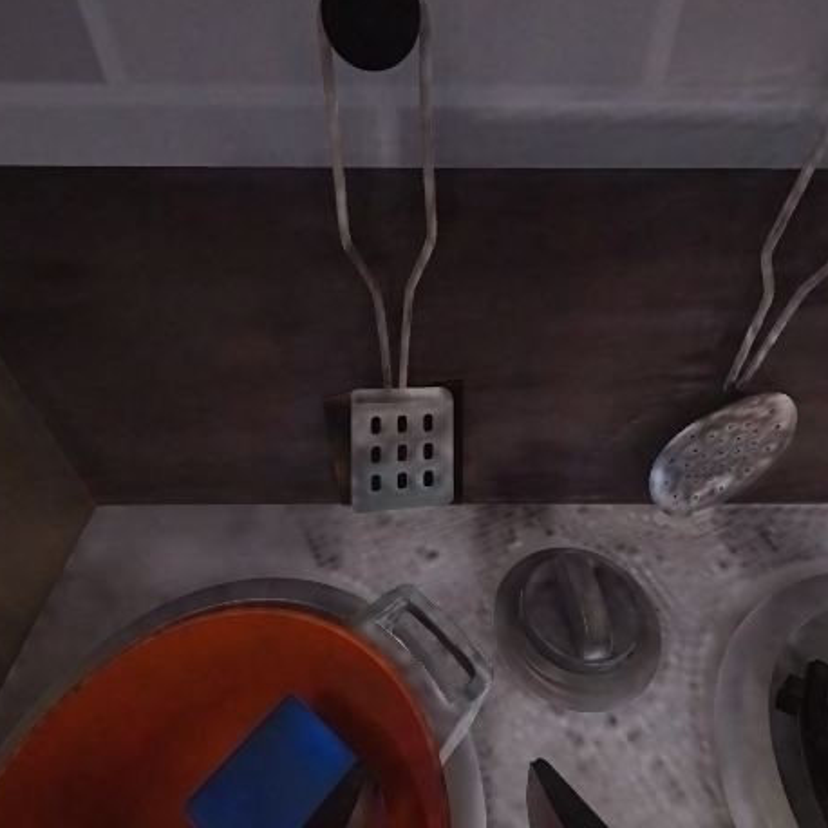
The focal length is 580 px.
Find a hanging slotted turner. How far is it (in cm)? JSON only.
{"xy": [404, 398], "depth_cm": 17.3}
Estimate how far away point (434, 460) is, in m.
0.18
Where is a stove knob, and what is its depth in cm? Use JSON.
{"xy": [601, 617], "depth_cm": 17.2}
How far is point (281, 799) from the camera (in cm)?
11.4
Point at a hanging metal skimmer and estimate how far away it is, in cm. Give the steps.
Location: (680, 445)
Opposite edges: (652, 499), (794, 404)
Size in the image = √((794 − 652)² + (499 − 404)²) = 171 px
Actual size ≈ 5.3 cm
Depth = focal length × actual size ÷ size in the image = 580 × 5.3 ÷ 171 = 18.0 cm
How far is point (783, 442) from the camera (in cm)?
19.3
